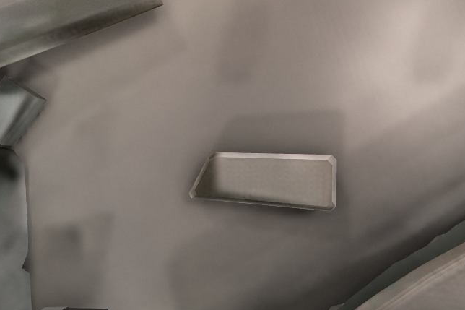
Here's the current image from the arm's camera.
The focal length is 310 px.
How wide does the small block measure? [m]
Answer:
0.021 m
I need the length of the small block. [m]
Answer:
0.055 m
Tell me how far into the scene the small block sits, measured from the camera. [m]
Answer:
0.124 m
